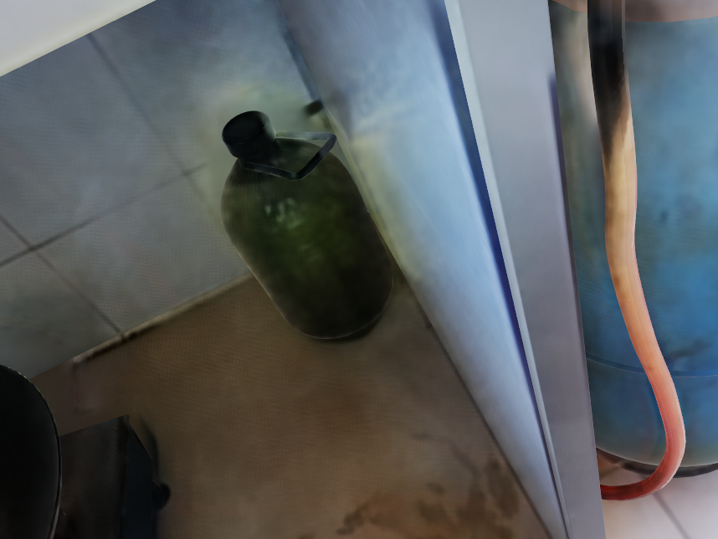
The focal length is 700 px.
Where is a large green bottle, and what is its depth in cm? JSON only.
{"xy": [317, 254], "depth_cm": 75.3}
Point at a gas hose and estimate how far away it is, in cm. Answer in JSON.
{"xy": [623, 146], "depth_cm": 30.2}
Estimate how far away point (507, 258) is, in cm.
25.5
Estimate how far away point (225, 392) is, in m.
0.87
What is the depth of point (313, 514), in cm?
74.0
